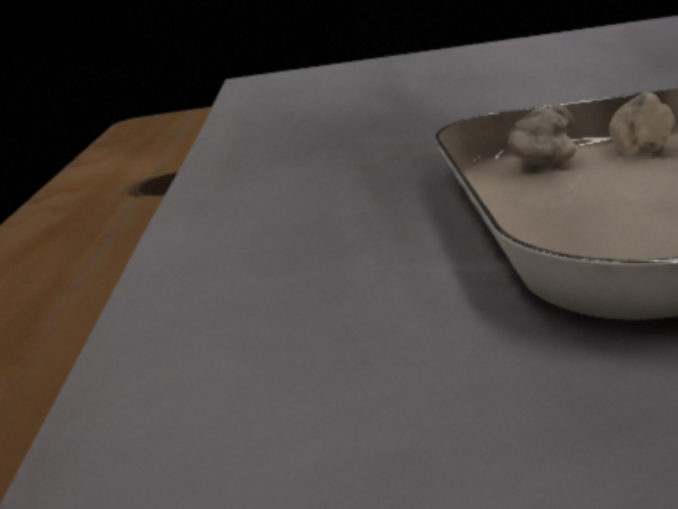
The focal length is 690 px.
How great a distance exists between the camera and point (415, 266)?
0.192 metres

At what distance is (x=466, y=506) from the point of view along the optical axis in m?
0.108

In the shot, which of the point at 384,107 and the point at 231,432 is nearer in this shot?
the point at 231,432

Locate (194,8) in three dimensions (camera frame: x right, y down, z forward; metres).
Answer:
(-0.281, -0.479, 1.334)

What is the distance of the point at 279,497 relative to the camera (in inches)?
4.56

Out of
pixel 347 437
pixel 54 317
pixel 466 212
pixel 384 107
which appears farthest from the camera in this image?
pixel 384 107

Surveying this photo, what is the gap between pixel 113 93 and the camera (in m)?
1.399

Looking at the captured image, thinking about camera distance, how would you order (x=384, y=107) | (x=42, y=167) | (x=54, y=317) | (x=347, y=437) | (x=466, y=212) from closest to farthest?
(x=347, y=437) < (x=466, y=212) < (x=54, y=317) < (x=384, y=107) < (x=42, y=167)

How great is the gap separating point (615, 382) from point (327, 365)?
5.9 cm

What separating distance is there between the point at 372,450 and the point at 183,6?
135.7cm

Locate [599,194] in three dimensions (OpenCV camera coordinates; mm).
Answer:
(82, -19, 215)

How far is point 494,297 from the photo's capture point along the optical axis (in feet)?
0.555

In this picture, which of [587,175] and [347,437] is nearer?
[347,437]

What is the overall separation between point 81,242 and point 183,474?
22.2 centimetres

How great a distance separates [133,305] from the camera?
0.637ft

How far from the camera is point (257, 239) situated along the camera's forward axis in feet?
0.754

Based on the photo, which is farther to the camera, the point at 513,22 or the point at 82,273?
the point at 513,22

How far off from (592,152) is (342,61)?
1.170m

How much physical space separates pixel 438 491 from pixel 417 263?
0.294 ft

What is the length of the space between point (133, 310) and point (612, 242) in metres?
0.130

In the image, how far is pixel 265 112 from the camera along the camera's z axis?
443 millimetres

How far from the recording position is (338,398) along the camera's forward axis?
0.457ft

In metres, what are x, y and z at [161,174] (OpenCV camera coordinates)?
(-0.108, -0.049, 0.421)
